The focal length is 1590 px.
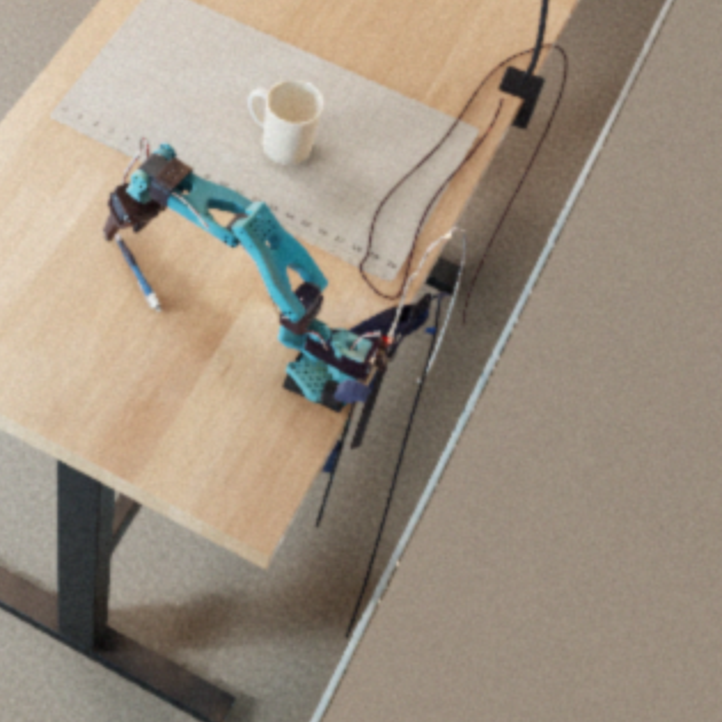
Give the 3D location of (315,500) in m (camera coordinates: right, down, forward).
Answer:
(-0.085, 0.253, 2.952)

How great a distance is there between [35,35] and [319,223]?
150.4 centimetres

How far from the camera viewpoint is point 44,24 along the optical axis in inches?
134.83

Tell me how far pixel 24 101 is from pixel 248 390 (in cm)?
55.1

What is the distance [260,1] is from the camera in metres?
2.36

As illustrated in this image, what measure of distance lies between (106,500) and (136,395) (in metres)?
0.33

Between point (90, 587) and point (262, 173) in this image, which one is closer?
point (262, 173)

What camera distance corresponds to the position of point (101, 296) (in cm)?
204.7

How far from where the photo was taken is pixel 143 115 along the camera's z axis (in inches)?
86.89

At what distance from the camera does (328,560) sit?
2.90m

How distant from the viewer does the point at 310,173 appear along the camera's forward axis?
7.214ft

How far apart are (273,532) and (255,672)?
91.7cm

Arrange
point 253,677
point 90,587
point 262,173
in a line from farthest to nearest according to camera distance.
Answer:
point 253,677
point 90,587
point 262,173

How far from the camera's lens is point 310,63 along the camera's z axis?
2.30 meters

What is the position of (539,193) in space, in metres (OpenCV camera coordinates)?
(0.374, -0.353, 3.397)

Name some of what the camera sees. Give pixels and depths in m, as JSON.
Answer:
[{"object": "mug", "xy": [292, 118], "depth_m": 2.211}]

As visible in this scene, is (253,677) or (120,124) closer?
(120,124)

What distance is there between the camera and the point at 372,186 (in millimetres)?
2202
